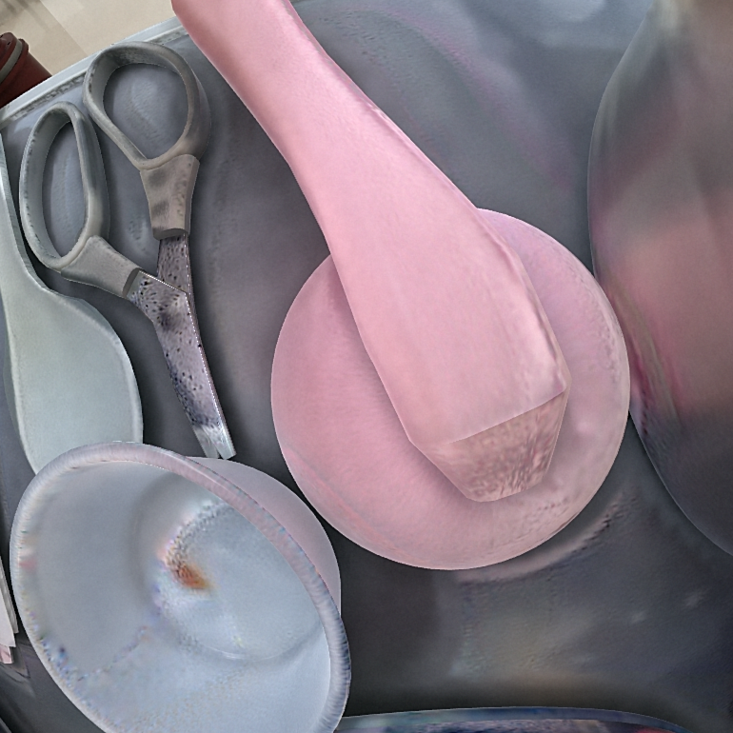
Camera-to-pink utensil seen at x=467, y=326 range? 57 mm
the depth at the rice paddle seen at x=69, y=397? 129 mm
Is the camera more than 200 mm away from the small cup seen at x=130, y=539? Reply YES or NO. NO
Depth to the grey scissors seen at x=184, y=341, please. 122 mm
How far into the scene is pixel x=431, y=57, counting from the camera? 129 mm
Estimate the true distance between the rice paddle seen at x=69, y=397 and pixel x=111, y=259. 52 mm
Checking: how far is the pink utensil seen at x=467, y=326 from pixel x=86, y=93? 176 mm
